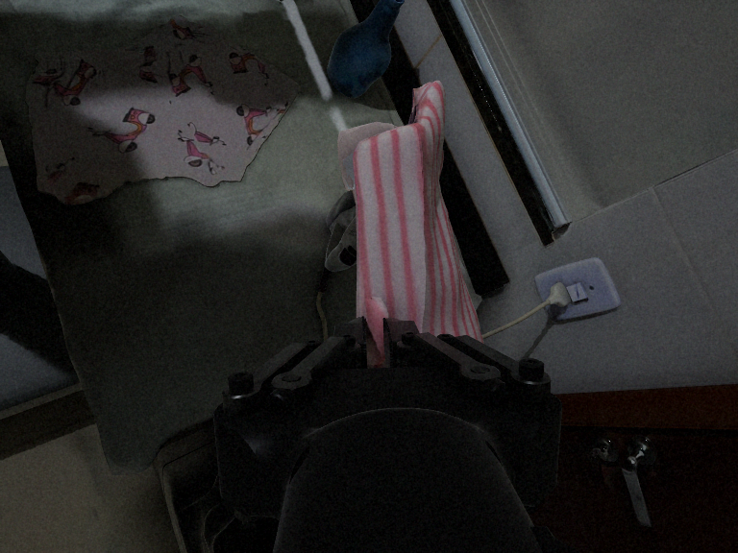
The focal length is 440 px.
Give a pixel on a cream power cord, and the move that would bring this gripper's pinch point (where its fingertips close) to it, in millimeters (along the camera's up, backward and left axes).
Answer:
(558,296), offset (-6, -422, -280)

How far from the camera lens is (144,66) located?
25.75 inches

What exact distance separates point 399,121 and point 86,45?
0.508 meters

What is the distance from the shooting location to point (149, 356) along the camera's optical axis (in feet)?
1.832

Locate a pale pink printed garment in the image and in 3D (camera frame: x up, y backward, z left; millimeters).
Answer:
[179,100], at (265, -663, 285)

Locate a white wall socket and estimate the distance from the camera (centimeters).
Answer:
(598, 280), 62.3 centimeters

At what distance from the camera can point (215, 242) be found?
0.633 m

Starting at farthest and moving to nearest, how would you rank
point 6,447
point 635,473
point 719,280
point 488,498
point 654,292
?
point 6,447, point 635,473, point 654,292, point 719,280, point 488,498

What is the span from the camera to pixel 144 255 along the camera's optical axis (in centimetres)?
58.8

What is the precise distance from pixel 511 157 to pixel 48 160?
0.644 m

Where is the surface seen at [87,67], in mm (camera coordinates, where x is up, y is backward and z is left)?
(292, -617, 393)

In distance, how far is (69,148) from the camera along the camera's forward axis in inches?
22.77

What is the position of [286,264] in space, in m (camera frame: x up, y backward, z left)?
(0.018, -0.673, 0.125)

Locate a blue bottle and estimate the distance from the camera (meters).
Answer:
[362, 54], 0.723 meters

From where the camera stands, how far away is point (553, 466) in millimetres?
116

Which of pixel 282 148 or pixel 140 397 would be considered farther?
pixel 282 148

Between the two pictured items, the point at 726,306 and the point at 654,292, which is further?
the point at 654,292

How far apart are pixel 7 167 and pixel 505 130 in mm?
1165

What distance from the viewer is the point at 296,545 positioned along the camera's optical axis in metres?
0.065

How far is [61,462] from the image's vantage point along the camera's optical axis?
1172 mm

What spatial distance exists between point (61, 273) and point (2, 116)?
21.7cm
